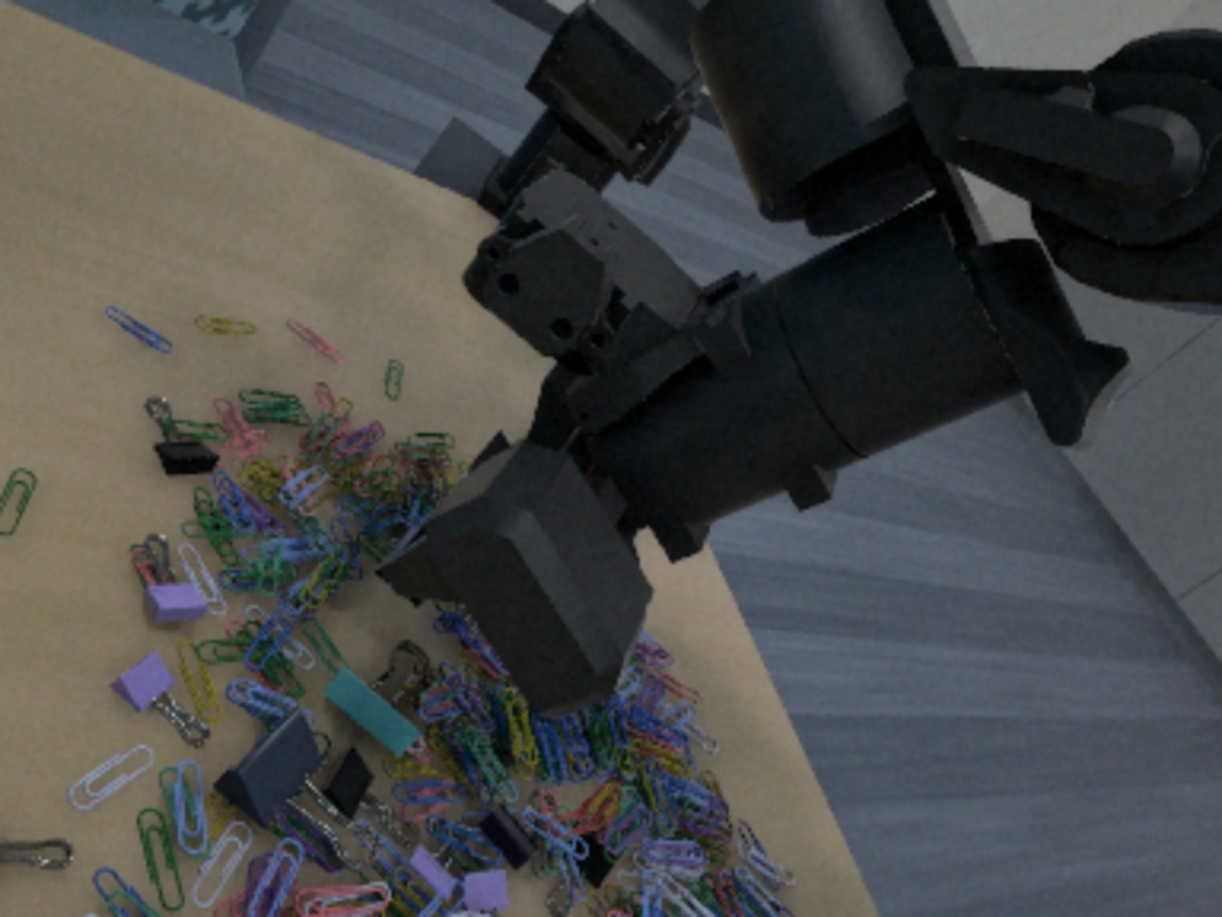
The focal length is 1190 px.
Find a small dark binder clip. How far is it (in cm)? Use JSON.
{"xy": [501, 829], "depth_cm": 37.6}
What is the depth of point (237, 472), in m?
0.428
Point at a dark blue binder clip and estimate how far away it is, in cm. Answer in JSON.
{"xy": [281, 772], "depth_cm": 33.8}
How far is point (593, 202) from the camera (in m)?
0.351
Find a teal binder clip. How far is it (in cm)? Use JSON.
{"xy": [377, 708], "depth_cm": 37.2}
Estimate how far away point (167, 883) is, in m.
0.309
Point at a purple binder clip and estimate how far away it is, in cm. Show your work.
Pixel: (138, 695)
Edge pixels: (132, 669), (192, 748)
Span in pixels = sqrt((192 - 132)^2 + (748 - 669)^2) = 99 px
Real span: about 2.8 cm
Distance = focal length * real span / span in pixels = 1190 * 2.8 / 99 = 33.7 cm
